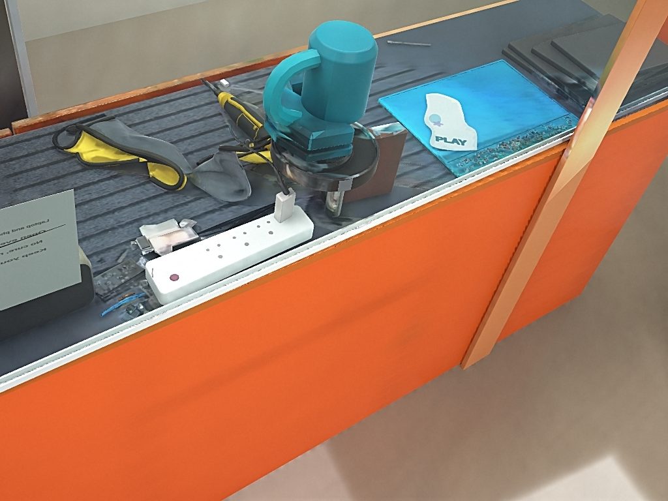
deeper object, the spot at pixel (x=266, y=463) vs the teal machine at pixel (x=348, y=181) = spot at pixel (x=266, y=463)
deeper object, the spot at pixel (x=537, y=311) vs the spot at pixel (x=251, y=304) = spot at pixel (x=537, y=311)
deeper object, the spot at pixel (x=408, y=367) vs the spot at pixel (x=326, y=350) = spot at pixel (x=408, y=367)
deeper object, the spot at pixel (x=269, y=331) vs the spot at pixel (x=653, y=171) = spot at pixel (x=653, y=171)
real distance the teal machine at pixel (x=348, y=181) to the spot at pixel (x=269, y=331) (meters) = 0.31
